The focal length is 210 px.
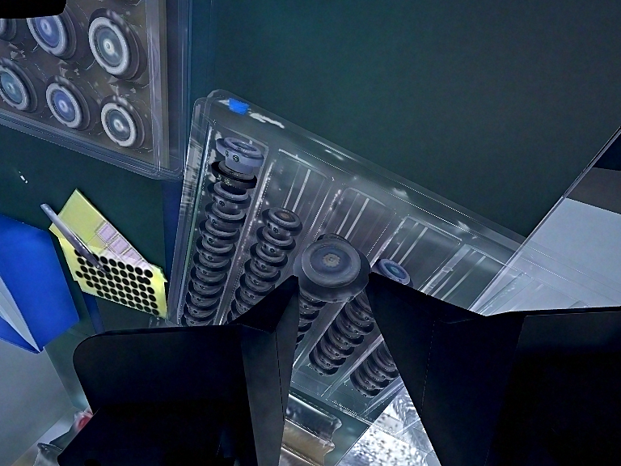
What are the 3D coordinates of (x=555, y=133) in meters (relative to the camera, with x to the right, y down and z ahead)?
(0.170, -0.069, 0.149)

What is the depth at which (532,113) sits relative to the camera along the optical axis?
0.147m

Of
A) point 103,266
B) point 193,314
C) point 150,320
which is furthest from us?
point 150,320

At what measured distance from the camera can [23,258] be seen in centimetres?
28.2

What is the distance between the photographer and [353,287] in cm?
10.0

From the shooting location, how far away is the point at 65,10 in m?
0.143

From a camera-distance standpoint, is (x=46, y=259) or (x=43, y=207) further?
(x=46, y=259)

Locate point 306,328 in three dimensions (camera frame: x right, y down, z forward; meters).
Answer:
(-0.004, 0.103, 0.233)

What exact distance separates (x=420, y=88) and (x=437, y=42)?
1.03 inches

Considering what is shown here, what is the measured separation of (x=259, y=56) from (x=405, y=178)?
15.0 cm

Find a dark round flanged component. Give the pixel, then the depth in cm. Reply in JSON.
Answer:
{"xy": [326, 260], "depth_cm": 10.8}

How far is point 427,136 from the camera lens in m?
0.165

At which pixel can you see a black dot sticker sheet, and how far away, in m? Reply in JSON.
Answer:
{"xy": [143, 290], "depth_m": 0.309}

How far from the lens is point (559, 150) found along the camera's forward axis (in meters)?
0.152

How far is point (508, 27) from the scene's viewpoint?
0.436ft

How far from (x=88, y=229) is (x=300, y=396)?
1.271ft

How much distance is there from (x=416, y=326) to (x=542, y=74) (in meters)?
0.189

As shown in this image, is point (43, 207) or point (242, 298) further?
point (43, 207)

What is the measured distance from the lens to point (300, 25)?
6.02 inches
